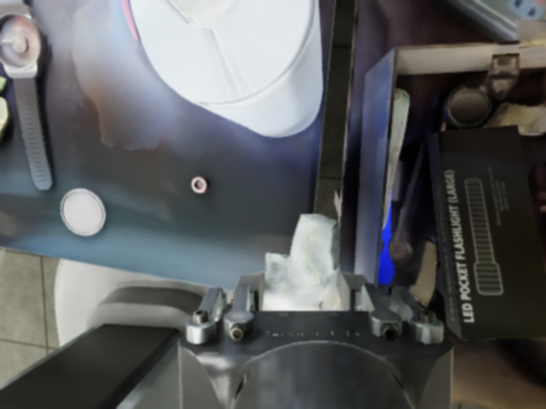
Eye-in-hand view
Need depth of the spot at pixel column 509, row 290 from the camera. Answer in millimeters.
293 mm

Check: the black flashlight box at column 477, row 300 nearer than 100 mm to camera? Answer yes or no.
no

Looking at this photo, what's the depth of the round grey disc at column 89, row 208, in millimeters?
304 mm

